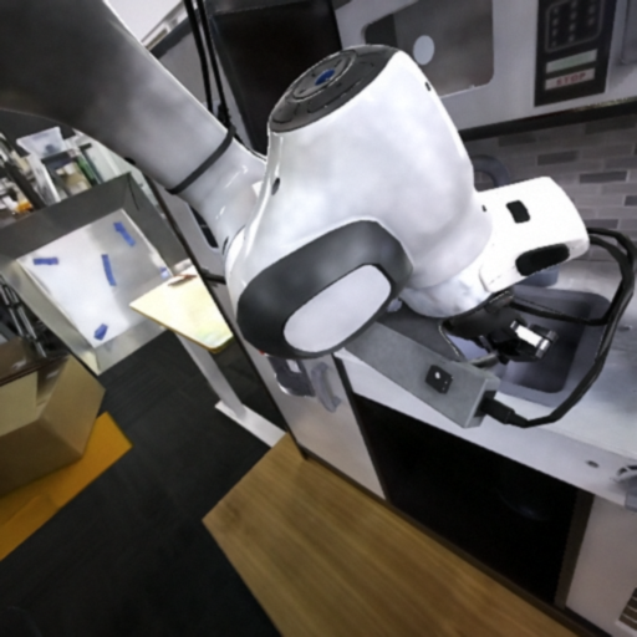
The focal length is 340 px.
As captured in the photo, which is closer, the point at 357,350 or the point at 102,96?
the point at 102,96

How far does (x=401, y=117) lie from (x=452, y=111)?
0.244 m

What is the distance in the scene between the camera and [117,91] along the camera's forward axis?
191 millimetres

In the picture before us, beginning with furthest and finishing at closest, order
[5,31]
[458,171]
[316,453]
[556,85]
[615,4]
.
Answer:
[316,453] > [556,85] > [615,4] > [458,171] > [5,31]

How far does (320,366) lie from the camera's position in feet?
1.670

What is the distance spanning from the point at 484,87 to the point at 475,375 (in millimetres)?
270

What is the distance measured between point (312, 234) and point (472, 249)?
10.4 cm

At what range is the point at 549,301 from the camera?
41.7cm

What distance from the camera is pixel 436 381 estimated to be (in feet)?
0.785

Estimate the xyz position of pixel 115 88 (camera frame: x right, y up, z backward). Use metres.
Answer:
(-0.114, 0.128, -0.190)

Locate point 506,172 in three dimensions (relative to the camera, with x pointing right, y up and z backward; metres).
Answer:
(0.218, 0.169, -0.393)

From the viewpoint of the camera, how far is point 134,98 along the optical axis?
0.198m

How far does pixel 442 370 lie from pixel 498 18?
11.53 inches

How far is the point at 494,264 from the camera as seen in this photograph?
220 millimetres

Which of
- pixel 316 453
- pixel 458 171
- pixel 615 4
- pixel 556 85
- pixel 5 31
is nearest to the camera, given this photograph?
pixel 5 31

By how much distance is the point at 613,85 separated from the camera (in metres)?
0.260

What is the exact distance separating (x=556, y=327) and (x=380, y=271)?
1.197ft

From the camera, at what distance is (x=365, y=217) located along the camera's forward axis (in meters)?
0.177

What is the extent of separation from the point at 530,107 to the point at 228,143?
0.266 metres

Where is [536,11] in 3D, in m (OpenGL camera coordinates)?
(0.169, 0.238, -0.263)

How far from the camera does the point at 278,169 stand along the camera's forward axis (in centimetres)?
17.2

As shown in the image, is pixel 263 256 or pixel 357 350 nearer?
pixel 263 256

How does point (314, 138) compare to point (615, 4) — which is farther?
point (615, 4)
